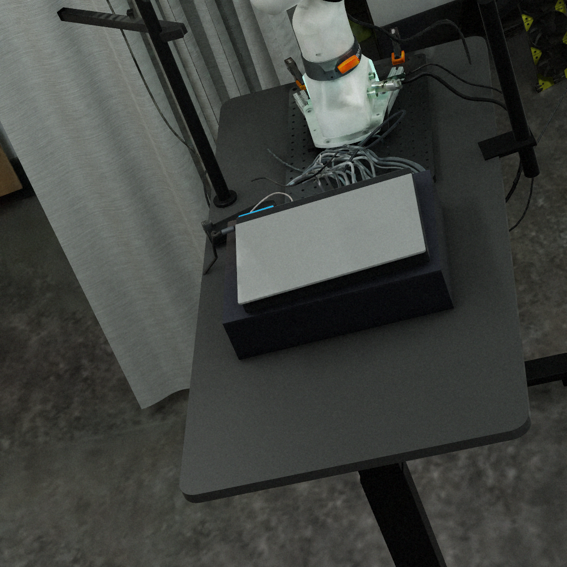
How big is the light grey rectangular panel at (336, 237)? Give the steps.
Actual size ≈ 34.3 cm
Edges: (237, 266), (421, 213)
Apparent size = sqrt((421 - 237)^2 + (266 - 213)^2) = 191 px
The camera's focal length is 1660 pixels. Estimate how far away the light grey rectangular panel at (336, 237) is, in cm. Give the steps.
Distance from the camera = focal length * actual size / apparent size = 1660 * 34.3 / 191 = 298.1 cm
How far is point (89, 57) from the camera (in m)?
3.839
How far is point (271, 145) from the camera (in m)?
3.502
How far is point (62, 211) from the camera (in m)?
4.037
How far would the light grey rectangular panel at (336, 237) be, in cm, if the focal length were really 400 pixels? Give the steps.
Distance from the camera = focal length * actual size / apparent size = 400 * 34.3 / 191 = 71.8 cm
